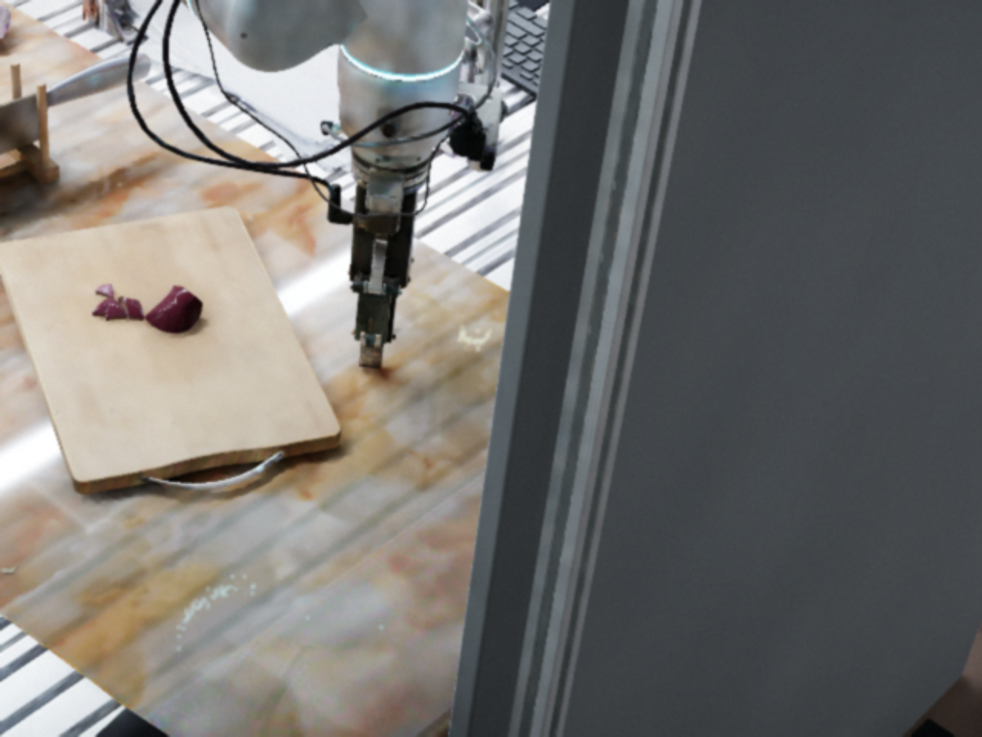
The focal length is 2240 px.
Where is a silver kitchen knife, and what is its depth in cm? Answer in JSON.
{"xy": [92, 74], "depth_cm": 214.3}
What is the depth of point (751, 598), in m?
2.011
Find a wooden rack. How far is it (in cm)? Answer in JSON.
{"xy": [28, 154], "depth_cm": 217.0}
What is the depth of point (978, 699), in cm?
279.7
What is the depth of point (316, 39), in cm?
174.5
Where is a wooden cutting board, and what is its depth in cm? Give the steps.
Location: (144, 412)
Edge pixels: (40, 390), (283, 307)
Apparent span = sqrt((283 - 40)^2 + (390 - 307)^2) = 257 px
Real span: about 23.9 cm
Distance from the camera = focal length * real span / apparent span = 2240 * 23.9 / 257 = 208.3 cm
